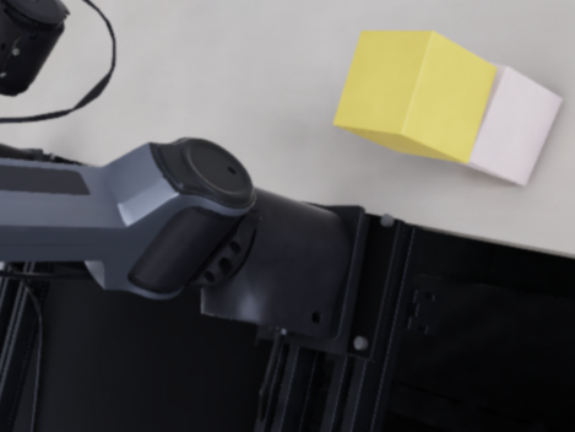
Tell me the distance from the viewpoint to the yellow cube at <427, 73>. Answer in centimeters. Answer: around 45.6 cm
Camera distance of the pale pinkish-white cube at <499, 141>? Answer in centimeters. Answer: around 50.1 cm
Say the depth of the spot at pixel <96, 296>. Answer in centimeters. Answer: around 93.9 cm
